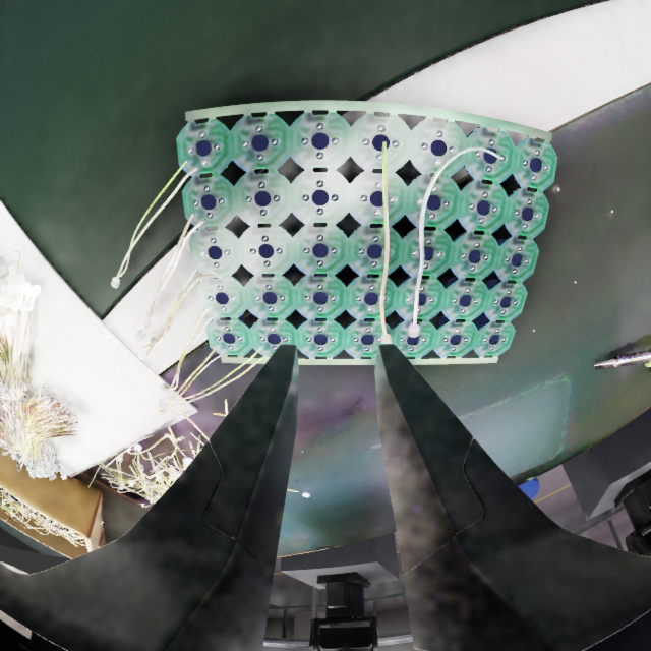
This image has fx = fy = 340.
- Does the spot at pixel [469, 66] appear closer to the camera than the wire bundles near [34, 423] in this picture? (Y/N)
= Y
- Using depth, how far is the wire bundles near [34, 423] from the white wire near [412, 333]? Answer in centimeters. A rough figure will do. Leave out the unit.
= 25
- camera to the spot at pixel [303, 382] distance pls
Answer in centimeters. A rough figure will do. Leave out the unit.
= 17
